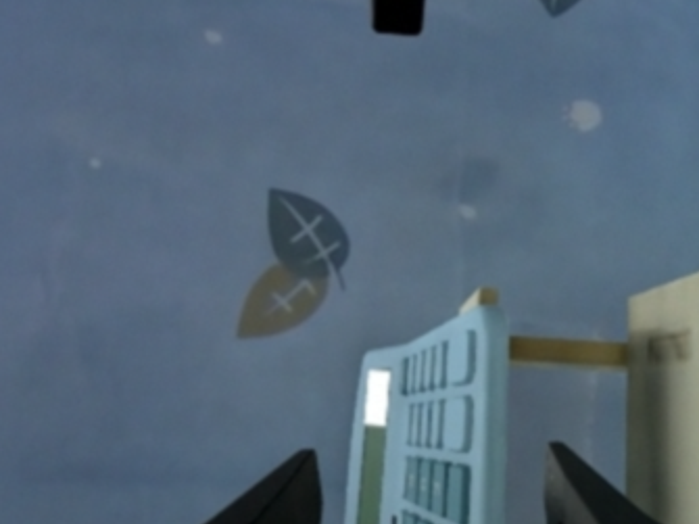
Less than 200 mm between the lens and point x=549, y=301? Answer: no
Give me the direct distance from point x=478, y=422 to point x=549, y=301. Answer in millimetres. Answer: About 196 mm apart.
For point x=478, y=422 and point x=556, y=299, whose distance to the camera is larger? Answer: I'd go with point x=556, y=299.
I'd like the distance from the camera to point x=662, y=191. Answer in millimetres. Answer: Close to 366 mm.
Kindly provide the distance between point x=556, y=299 and point x=334, y=124. Answer in millimetres. Answer: Around 178 mm.
Tell me the distance between the camera and point x=597, y=264. Answer in millimetres. Answer: The camera is 351 mm from point x=597, y=264.
Guess how far point x=7, y=113 is from the lens. Answer in millimetres. Answer: Approximately 393 mm.
Quick one: depth of point x=334, y=124 in millimetres? Answer: Around 385 mm.
